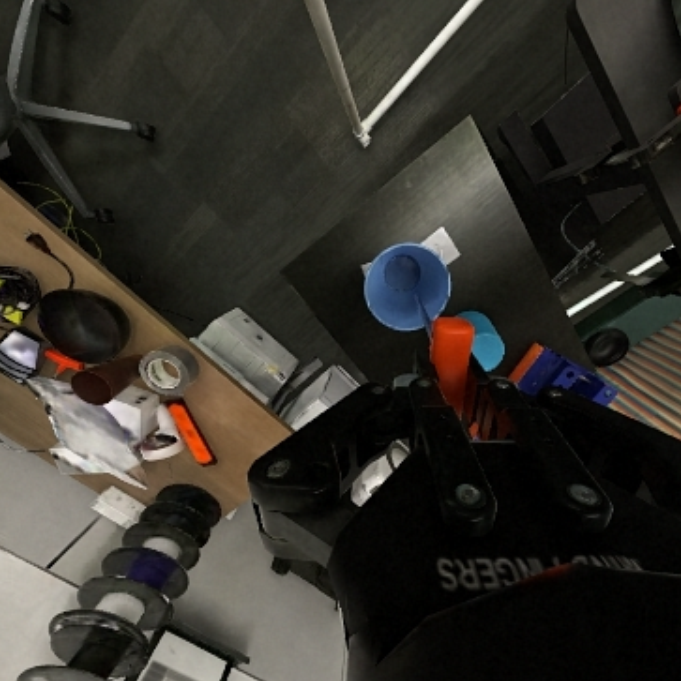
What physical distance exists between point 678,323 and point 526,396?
5.443 feet

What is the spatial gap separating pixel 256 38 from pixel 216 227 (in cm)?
66.7

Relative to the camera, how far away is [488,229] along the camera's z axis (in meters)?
0.40

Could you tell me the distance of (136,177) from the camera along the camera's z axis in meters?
1.46

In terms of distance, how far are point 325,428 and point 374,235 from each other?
386mm

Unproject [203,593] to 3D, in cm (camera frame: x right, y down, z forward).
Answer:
(-42.5, 86.7, 104.6)

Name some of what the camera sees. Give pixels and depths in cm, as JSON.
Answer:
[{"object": "filament spool", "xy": [169, 539], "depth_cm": 86.5}, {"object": "white handheld gadget", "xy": [169, 428], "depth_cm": 86.4}]

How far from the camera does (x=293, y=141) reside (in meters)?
1.31

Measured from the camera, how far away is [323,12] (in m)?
0.63

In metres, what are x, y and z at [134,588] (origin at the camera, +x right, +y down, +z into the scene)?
(-0.434, 0.565, 0.725)

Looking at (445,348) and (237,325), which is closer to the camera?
(445,348)

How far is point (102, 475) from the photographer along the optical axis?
1012 mm

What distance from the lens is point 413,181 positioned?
1.325ft

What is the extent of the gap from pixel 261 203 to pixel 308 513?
4.843 ft

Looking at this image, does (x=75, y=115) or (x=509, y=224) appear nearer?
(x=509, y=224)

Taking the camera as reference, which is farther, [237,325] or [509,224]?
[237,325]

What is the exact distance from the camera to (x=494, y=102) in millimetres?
1130

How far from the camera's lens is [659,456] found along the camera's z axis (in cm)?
6.6
